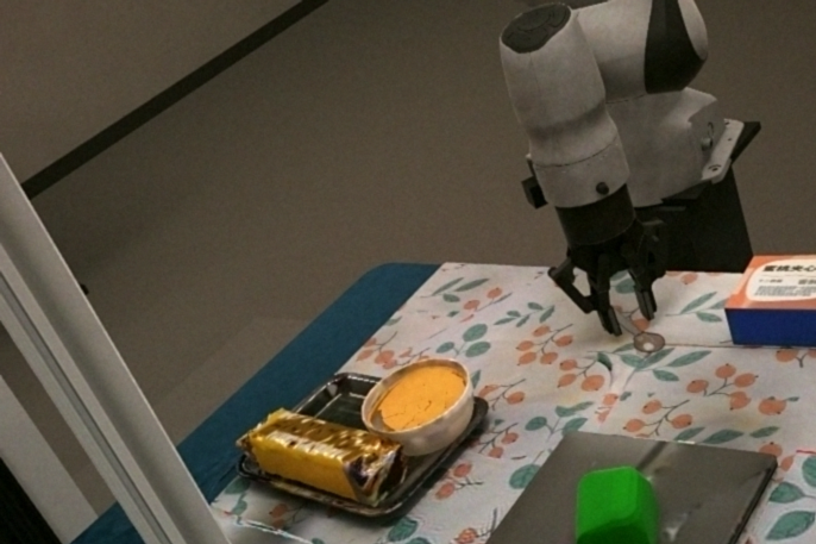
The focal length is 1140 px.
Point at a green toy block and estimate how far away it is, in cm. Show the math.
Pixel: (613, 501)
Edges: (577, 516), (658, 516)
Span in the image = 658 - 577 = 81 px
Real span: about 7.0 cm
Distance from the camera = focal length * real span / span in the image = 1140 * 7.0 / 81 = 98.5 cm
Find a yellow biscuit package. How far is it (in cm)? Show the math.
Pixel: (341, 457)
Edges: (312, 485), (332, 422)
Span in the image = sqrt((332 - 312)^2 + (485 - 422)^2) = 66 px
Real span: about 6.8 cm
Distance from the camera = focal length * real span / span in the image = 1140 * 6.8 / 66 = 117.5 cm
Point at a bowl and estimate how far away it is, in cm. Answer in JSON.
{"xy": [447, 433], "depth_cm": 113.7}
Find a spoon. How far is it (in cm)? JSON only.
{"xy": [645, 338], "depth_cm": 121.4}
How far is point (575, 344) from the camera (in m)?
1.25
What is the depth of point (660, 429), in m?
1.08
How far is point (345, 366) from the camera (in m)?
1.39
